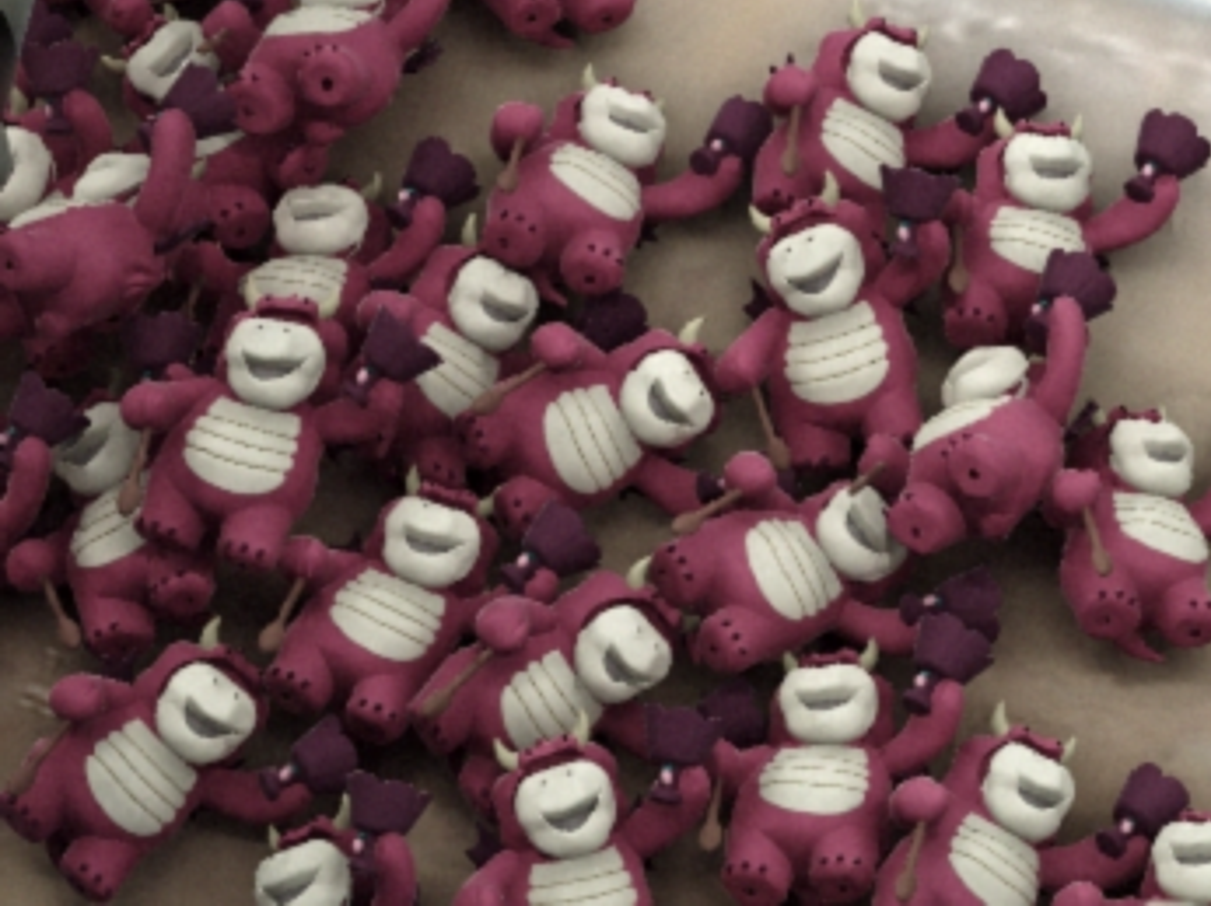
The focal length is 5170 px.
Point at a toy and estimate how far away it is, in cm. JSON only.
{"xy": [827, 278], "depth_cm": 143.1}
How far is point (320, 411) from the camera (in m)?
1.399
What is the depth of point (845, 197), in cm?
146.0
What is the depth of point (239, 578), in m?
1.431
